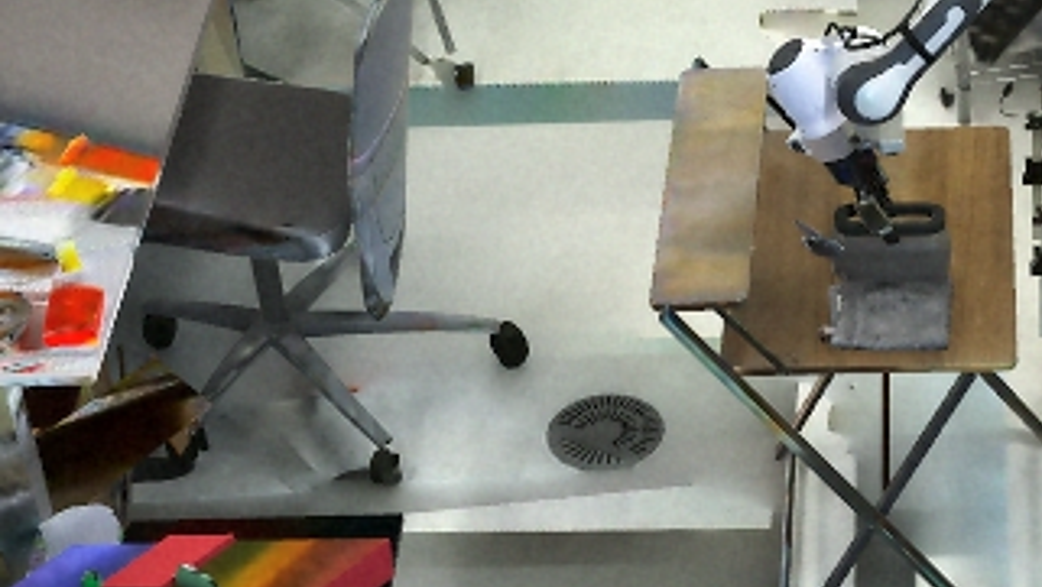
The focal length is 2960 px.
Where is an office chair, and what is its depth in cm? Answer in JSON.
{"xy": [293, 173], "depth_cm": 523.5}
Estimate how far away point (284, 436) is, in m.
5.468
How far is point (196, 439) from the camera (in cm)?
538.5
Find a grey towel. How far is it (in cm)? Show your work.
Location: (871, 306)
Edge pixels: (831, 312), (951, 312)
Apparent size = 951 − 831 = 120 px
Physical size ≈ 18.8 cm
Depth = focal length × physical size ÷ apparent size = 2960 × 18.8 ÷ 120 = 463.7 cm
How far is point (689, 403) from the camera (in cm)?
549.1
